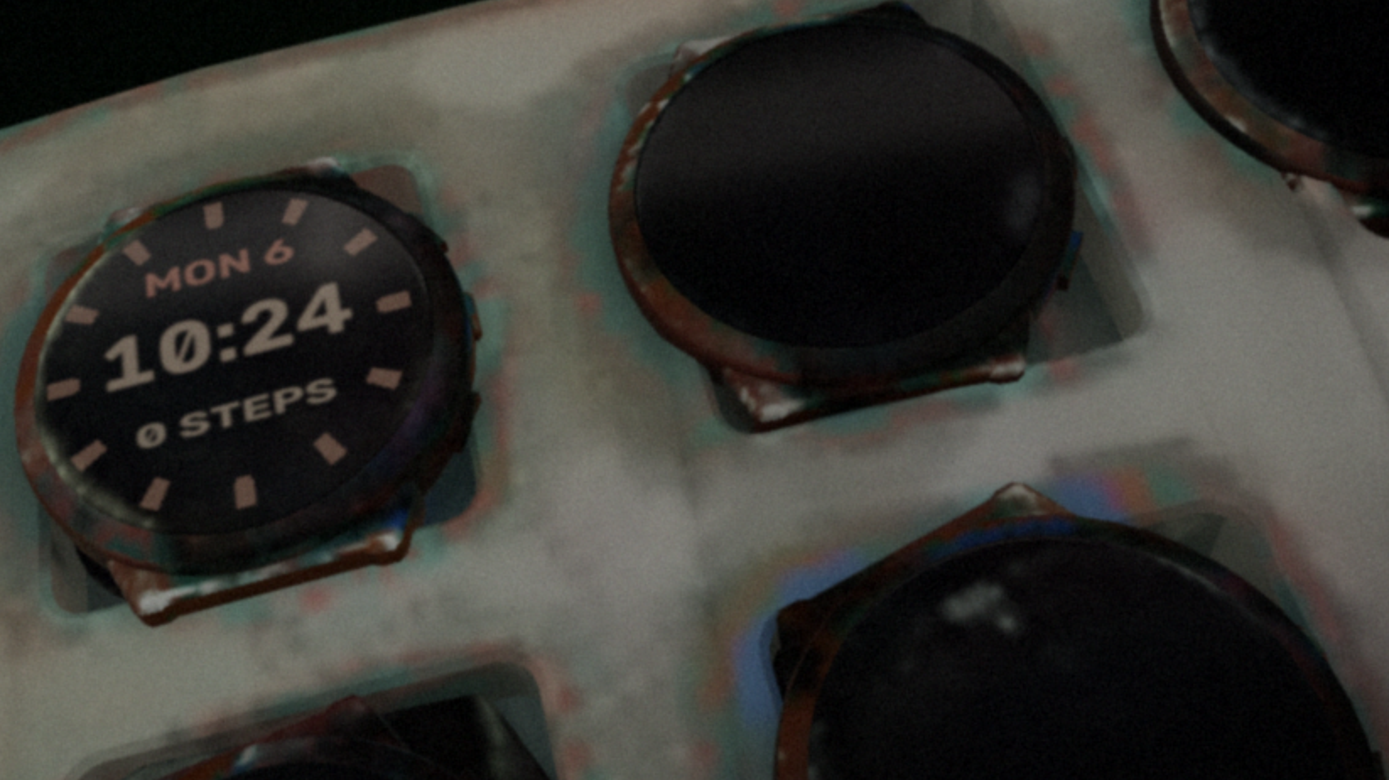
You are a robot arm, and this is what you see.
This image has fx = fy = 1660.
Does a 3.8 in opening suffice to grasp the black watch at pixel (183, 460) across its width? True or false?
True
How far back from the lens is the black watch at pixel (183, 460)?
About 0.184 m
